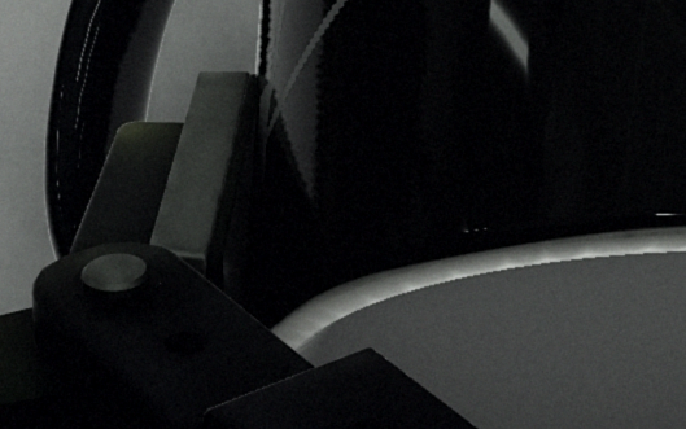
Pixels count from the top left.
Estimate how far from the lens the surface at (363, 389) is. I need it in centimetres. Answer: 9.9 centimetres
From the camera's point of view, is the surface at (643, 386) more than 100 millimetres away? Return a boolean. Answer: true
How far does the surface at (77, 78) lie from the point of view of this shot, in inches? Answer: 7.9 inches
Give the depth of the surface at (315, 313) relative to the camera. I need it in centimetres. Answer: 12.9 centimetres
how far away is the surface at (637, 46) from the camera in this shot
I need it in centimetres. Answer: 11.6 centimetres
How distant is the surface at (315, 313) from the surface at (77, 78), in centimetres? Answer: 8.1 centimetres
